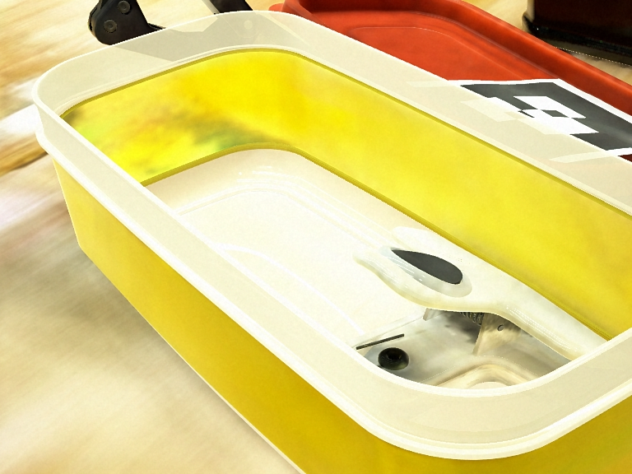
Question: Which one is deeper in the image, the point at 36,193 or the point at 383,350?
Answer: The point at 36,193.

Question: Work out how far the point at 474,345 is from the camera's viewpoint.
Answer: 0.306 meters.

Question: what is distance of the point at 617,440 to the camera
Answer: 0.242 meters.

